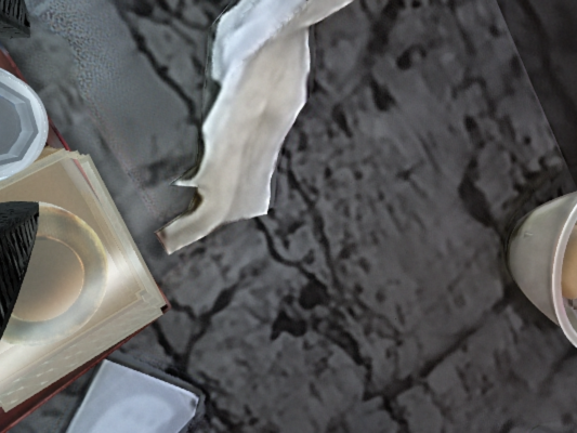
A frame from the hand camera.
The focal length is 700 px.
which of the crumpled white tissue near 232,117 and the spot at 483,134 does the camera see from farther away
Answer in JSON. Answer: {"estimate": "spot at 483,134"}
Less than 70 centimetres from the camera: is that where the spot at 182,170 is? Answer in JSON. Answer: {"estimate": true}
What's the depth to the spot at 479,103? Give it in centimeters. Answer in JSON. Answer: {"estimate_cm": 43.3}
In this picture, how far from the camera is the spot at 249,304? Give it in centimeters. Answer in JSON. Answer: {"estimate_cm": 37.0}
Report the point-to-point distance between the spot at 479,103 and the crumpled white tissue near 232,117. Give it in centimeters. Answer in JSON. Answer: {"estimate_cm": 17.3}
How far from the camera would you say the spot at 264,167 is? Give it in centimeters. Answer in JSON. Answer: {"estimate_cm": 35.4}
